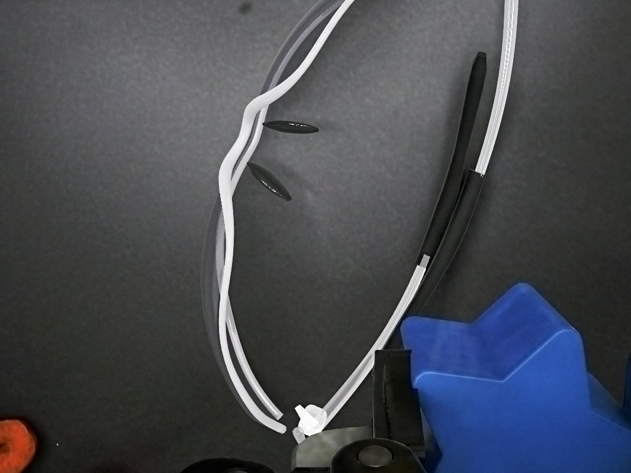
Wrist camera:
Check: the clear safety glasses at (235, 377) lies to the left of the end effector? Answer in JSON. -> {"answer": true}
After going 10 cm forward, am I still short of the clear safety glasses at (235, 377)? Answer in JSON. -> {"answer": false}
